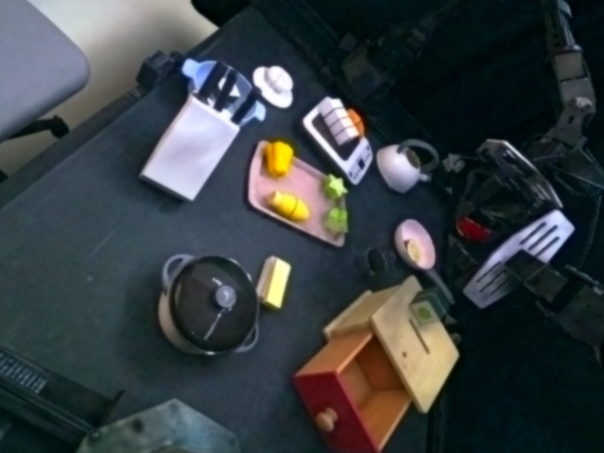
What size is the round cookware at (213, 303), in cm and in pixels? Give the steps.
Actual span ≈ 11.7 cm
Endpoints: (213, 254), (213, 354)
Span in the image = 354 - 254 = 100 px
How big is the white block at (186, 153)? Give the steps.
Actual span ≈ 13.0 cm
Endpoints: (163, 190), (216, 110)
Span in the image = sqrt((216 - 163)^2 + (190 - 110)^2) = 96 px
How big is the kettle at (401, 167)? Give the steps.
Actual span ≈ 14.8 cm
Endpoints: (377, 177), (438, 154)
Span in the image = sqrt((438 - 377)^2 + (177 - 154)^2) = 65 px
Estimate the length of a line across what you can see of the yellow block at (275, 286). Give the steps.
Actual span ≈ 7.4 cm
Endpoints: (271, 307), (282, 260)
Span in the image = sqrt((282 - 271)^2 + (307 - 260)^2) = 48 px
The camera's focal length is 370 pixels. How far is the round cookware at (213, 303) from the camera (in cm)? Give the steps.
Distance from the camera = focal length * actual span / span in the image = 370 * 11.7 / 100 = 43.3 cm
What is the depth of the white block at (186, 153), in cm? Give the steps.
Distance from the camera = focal length * actual span / span in the image = 370 * 13.0 / 96 = 50.1 cm
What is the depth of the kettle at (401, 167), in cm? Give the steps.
Distance from the camera = focal length * actual span / span in the image = 370 * 14.8 / 65 = 84.2 cm
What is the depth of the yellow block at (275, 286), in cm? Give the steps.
Distance from the camera = focal length * actual span / span in the image = 370 * 7.4 / 48 = 57.0 cm
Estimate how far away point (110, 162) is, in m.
0.501
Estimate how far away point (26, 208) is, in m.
0.419
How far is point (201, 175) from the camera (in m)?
0.496
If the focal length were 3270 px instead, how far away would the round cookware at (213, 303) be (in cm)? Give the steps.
Distance from the camera = focal length * actual span / span in the image = 3270 * 11.7 / 100 = 382.6 cm
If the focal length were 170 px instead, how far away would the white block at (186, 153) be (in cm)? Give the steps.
Distance from the camera = focal length * actual span / span in the image = 170 * 13.0 / 96 = 23.0 cm
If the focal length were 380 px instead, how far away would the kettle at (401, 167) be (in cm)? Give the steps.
Distance from the camera = focal length * actual span / span in the image = 380 * 14.8 / 65 = 86.5 cm
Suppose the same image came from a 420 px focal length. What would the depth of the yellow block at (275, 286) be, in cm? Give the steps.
Distance from the camera = focal length * actual span / span in the image = 420 * 7.4 / 48 = 64.8 cm
